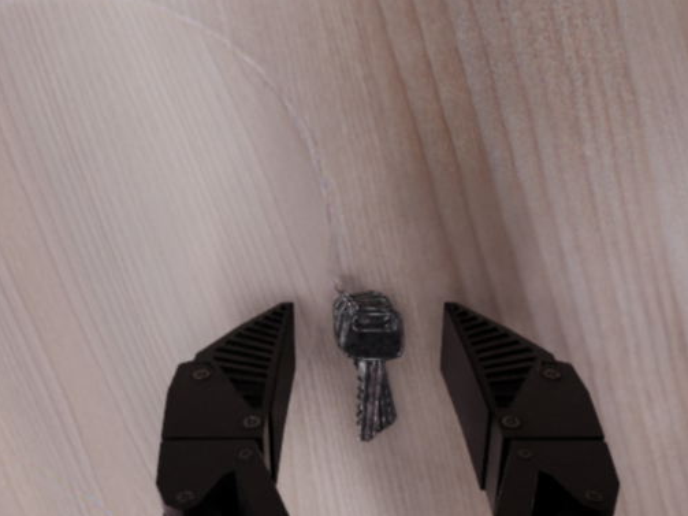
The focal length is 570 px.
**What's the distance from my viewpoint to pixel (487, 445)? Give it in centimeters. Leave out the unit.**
14.5

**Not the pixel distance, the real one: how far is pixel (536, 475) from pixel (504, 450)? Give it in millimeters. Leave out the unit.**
15

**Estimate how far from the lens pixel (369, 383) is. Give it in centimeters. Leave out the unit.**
20.8

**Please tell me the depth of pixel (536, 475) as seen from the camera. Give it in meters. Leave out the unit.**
0.120

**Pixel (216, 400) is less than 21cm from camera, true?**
Yes

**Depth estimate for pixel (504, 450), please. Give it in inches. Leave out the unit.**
5.3

